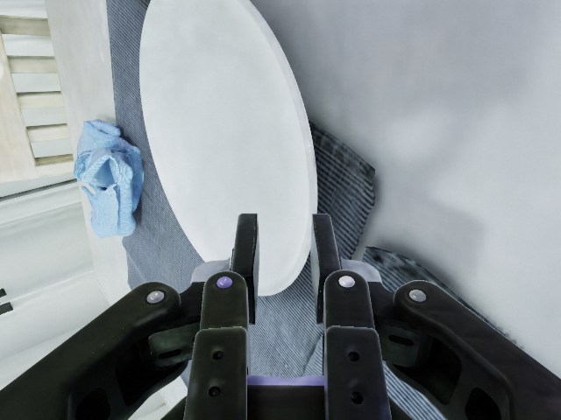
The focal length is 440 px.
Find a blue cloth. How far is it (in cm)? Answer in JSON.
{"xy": [125, 177], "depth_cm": 41.1}
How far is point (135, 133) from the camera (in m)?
0.439
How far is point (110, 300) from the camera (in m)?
0.837
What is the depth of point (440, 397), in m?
0.116
